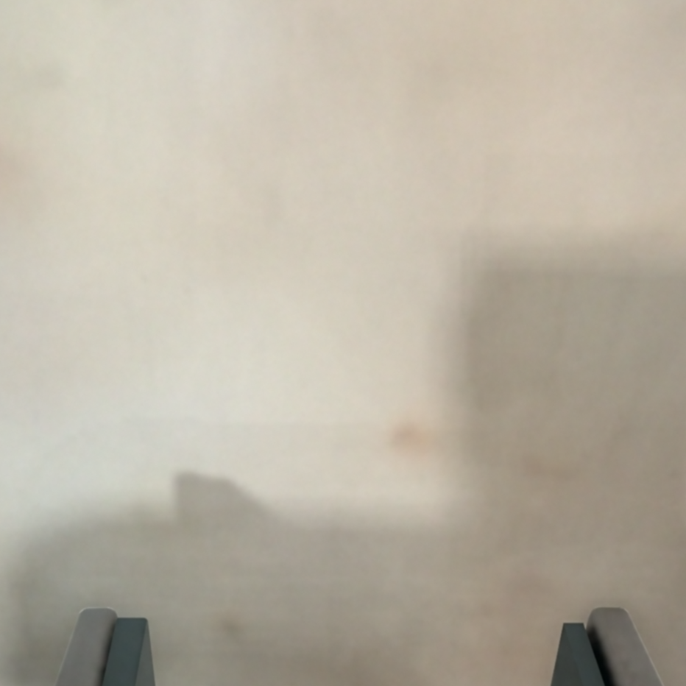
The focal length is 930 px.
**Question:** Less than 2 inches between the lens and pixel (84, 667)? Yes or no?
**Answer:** No

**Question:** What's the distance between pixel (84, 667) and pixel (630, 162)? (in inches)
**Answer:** About 2.9 inches

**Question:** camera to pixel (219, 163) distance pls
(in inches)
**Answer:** About 3.9 inches

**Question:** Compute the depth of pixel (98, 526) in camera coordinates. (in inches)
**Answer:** About 4.9 inches

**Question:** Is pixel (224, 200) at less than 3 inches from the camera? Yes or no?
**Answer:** No

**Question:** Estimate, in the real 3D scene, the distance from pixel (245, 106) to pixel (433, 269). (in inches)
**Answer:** About 1.1 inches

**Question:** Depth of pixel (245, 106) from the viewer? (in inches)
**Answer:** About 3.7 inches

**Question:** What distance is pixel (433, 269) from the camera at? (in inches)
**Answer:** About 4.1 inches

